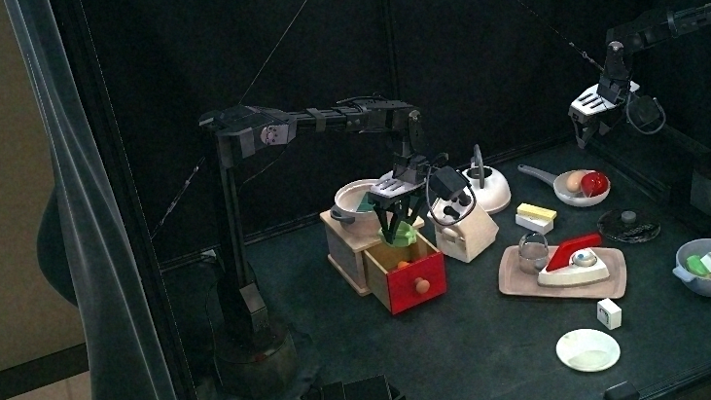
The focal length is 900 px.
Point column 441, row 369 closer than the dark round kitchenware at column 643, row 225? Answer yes or no.

Yes.

Report the depth value at point column 159, row 23. (Unit: m)

Approx. 1.60 m.

Find the depth of the white round dish at column 586, row 346. (Unit: m)

Approx. 1.46 m.

What distance is the pink rectangular slab at column 618, row 284 from the camera at? (Unit: m)

Approx. 1.58 m.

Determine whether point column 215, row 380 is located at a distance greater than 3 m from the camera. Answer yes or no.

No.

